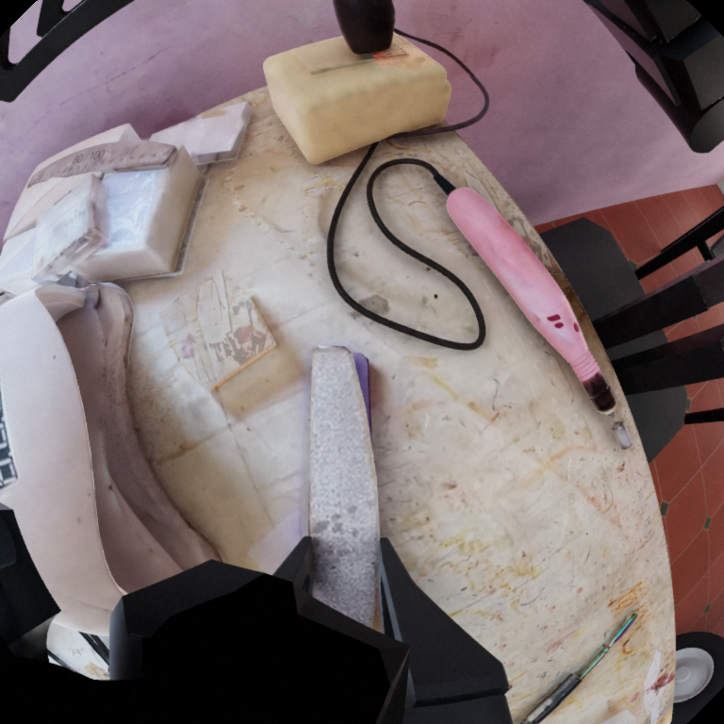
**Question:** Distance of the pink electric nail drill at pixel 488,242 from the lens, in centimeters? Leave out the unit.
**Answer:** 14.9

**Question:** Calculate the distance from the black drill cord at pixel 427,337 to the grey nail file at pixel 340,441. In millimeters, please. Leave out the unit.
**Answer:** 64

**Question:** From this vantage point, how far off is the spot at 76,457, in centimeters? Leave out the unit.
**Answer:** 7.4

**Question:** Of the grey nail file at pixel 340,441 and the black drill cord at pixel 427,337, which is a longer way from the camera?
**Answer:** black drill cord

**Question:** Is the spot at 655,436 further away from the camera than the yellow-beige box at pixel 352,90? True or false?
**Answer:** True

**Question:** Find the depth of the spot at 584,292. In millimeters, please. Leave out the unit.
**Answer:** 629

